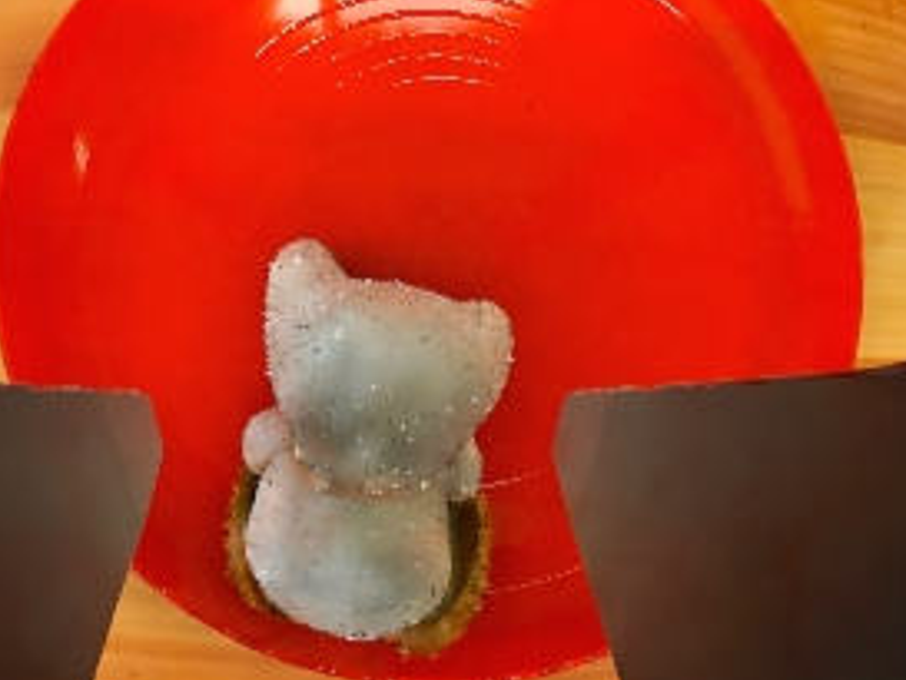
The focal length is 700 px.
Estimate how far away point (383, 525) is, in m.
0.103
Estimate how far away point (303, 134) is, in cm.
14.4
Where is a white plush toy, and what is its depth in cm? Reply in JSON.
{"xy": [386, 363], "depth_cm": 9.6}
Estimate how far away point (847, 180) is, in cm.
12.7
